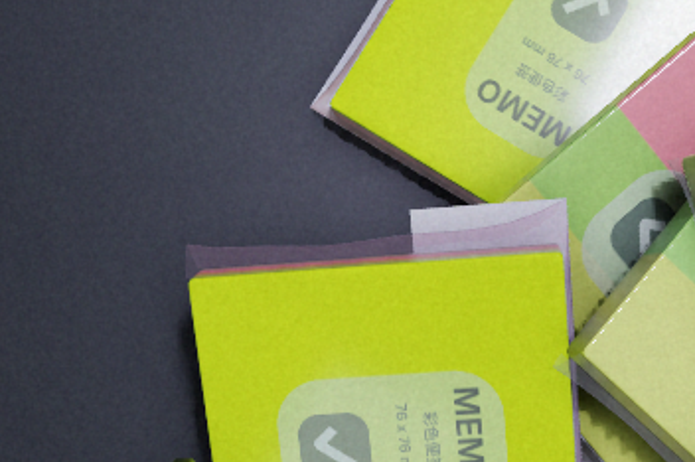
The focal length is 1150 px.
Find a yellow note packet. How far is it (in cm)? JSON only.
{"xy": [334, 435], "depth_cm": 24.2}
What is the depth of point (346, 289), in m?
0.235
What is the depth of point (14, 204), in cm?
27.1
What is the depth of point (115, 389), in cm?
26.8
